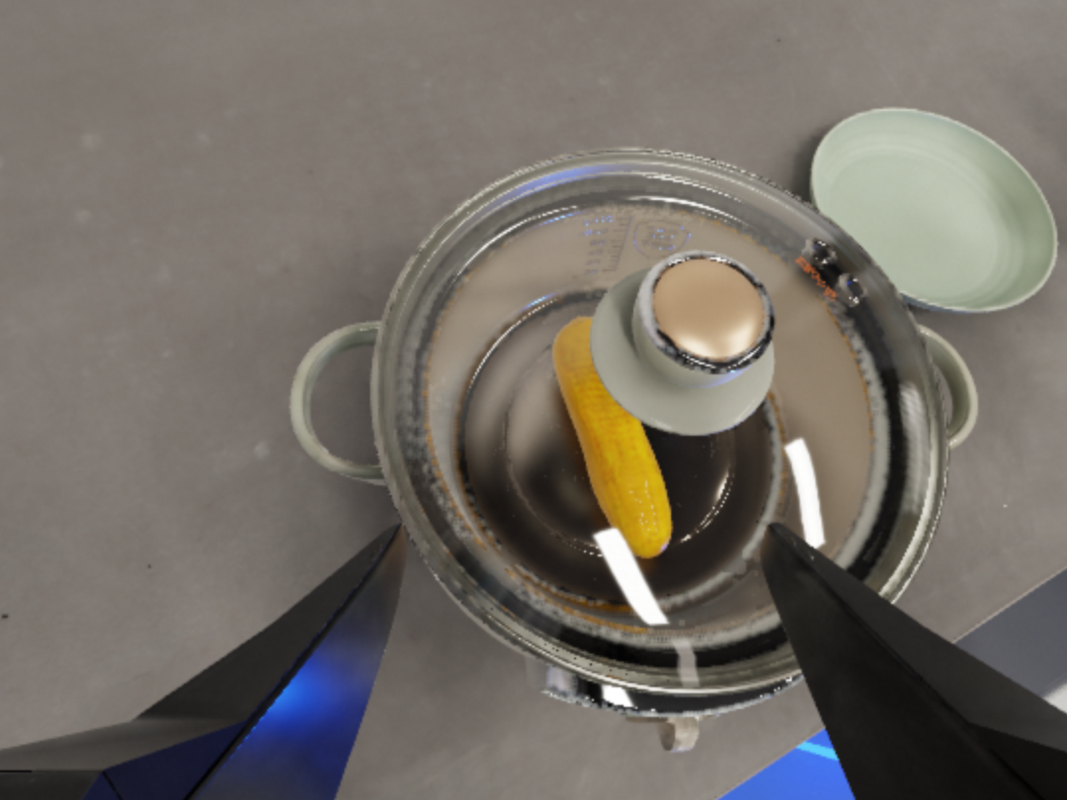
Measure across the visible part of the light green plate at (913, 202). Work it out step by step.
Real size ≈ 19.7 cm
Edge pixels: (851, 116), (1025, 298)
Size in the image = √((1025 − 851)² + (298 − 116)²) = 252 px
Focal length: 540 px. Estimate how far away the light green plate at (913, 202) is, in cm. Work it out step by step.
Distance from the camera = focal length × real size / size in the image = 540 × 19.7 / 252 = 42.2 cm
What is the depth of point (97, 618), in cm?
29.4
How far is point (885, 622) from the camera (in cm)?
9.3
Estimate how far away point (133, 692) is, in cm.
28.4
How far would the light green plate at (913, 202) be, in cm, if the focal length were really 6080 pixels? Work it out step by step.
Distance from the camera = focal length × real size / size in the image = 6080 × 19.7 / 252 = 475.3 cm
